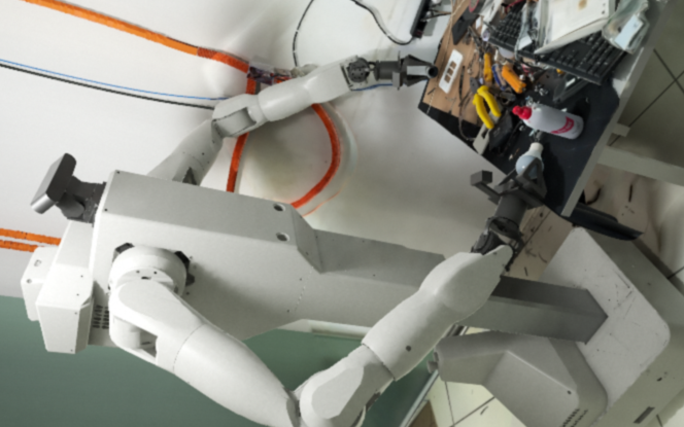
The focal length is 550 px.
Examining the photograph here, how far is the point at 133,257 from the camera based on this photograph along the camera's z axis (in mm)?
1134

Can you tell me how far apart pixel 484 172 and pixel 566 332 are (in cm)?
77.3

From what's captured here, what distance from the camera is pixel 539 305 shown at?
1531 millimetres

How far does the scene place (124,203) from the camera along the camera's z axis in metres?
1.153

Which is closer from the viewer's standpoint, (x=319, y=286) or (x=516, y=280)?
(x=319, y=286)

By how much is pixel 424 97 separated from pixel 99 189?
106.9cm

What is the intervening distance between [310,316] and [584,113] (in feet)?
2.523

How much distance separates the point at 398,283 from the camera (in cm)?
135.3

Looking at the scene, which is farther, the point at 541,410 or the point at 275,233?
the point at 541,410

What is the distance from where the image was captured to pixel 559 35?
1.119m

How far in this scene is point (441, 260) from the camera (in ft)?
4.953

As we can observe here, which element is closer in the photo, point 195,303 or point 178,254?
point 178,254

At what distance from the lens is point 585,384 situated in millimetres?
1549

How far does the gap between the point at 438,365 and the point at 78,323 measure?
102.1 centimetres

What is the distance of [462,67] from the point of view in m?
1.611

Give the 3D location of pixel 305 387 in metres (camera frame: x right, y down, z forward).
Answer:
(-0.065, 0.308, 0.972)

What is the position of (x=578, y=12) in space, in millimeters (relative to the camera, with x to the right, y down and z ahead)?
(476, -405, 1105)
